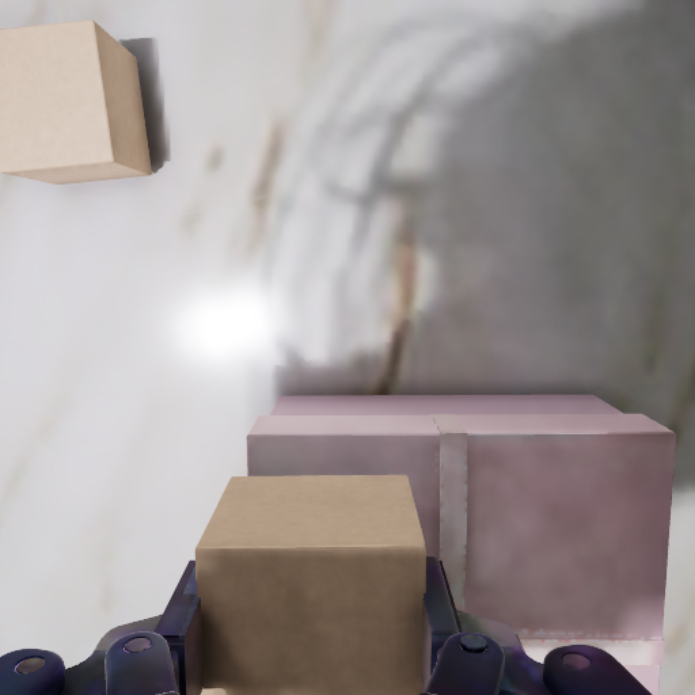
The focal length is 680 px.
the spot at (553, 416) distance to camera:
0.256 m
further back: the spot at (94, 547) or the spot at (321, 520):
the spot at (94, 547)
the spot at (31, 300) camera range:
0.299 m
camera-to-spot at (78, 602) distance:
0.320 m
